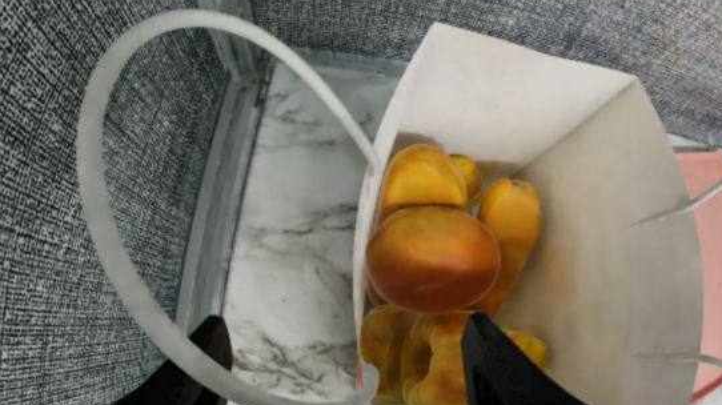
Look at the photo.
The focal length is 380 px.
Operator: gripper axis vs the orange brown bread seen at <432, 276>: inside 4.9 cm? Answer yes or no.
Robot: No.
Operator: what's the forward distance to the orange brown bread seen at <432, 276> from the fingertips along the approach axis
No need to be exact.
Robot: 10 cm.
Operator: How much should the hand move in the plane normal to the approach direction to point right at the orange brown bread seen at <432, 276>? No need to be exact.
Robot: Right: 5 cm / down: 8 cm.
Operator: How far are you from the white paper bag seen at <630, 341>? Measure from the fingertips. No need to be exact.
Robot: 17 cm.
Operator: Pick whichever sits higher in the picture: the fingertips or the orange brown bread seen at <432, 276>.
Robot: The orange brown bread seen at <432, 276>.
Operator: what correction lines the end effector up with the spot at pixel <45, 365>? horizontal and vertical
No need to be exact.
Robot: Left: 20 cm / down: 11 cm.
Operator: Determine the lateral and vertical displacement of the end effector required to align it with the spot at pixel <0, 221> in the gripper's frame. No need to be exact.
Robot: Left: 19 cm / down: 1 cm.
